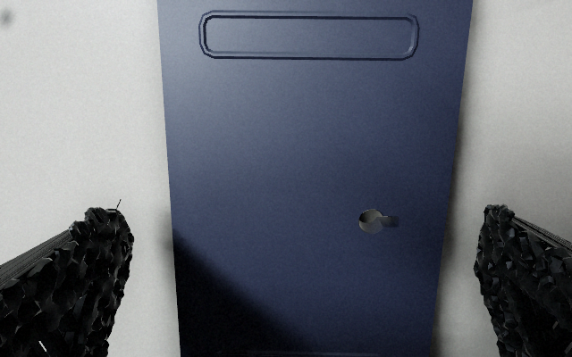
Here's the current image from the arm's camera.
Where's pixel <58, 15> relative to the claw, left or right? left
What's the along-axis gap between the gripper tips and pixel <349, 112>? I need it in cm. 1.3
Which direction and how far sideways to align the fingertips with pixel <537, 48>? I need it in cm. right: 6.2
How far is it, along the gripper's heading, from the fingertips to pixel <537, 48>? I need it in cm. 2.8
Quick one: is pixel <349, 112> leftward of the tool tip? Nope
